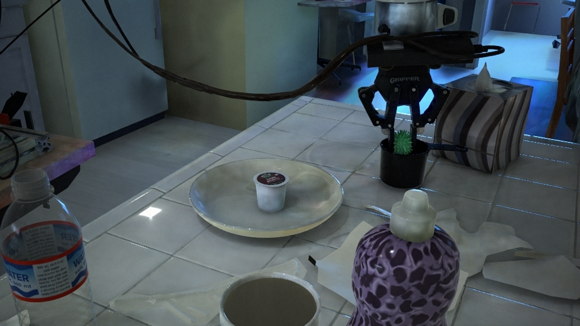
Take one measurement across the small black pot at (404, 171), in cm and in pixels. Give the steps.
True size: about 6.4 cm
Edge pixels: (423, 182), (424, 142)
Size in the image = sqrt((424 - 423)^2 + (182 - 142)^2) = 40 px
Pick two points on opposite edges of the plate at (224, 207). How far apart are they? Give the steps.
True size: about 21.6 cm
Edge pixels: (188, 197), (343, 197)
Size in the image = 343 - 188 = 155 px
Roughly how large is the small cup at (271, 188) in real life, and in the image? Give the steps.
True size: about 6.0 cm
Edge pixels: (271, 170), (271, 212)
Size in the image = 212 - 170 = 42 px
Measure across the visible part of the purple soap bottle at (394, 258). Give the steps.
True size: about 6.3 cm
Edge pixels: (354, 254), (460, 265)
Size in the image = sqrt((460 - 354)^2 + (265 - 254)^2) = 107 px
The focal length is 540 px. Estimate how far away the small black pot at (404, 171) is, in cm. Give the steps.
Depth = focal length * true size / size in the image = 540 * 6.4 / 40 = 86.4 cm
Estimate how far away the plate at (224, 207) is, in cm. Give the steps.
Depth = focal length * true size / size in the image = 540 * 21.6 / 155 = 75.3 cm
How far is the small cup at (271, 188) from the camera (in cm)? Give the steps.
Depth = focal length * true size / size in the image = 540 * 6.0 / 42 = 77.1 cm
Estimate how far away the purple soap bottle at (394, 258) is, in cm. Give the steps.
Depth = focal length * true size / size in the image = 540 * 6.3 / 107 = 31.8 cm
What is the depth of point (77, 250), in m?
0.444
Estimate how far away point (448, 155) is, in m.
0.938
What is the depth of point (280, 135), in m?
1.038
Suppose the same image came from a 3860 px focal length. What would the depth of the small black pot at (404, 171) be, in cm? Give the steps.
Depth = focal length * true size / size in the image = 3860 * 6.4 / 40 = 617.6 cm
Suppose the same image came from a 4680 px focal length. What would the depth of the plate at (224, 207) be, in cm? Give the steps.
Depth = focal length * true size / size in the image = 4680 * 21.6 / 155 = 652.2 cm
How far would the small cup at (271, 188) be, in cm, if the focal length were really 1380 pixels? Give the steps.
Depth = focal length * true size / size in the image = 1380 * 6.0 / 42 = 197.1 cm
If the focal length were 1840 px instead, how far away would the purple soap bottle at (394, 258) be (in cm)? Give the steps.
Depth = focal length * true size / size in the image = 1840 * 6.3 / 107 = 108.3 cm
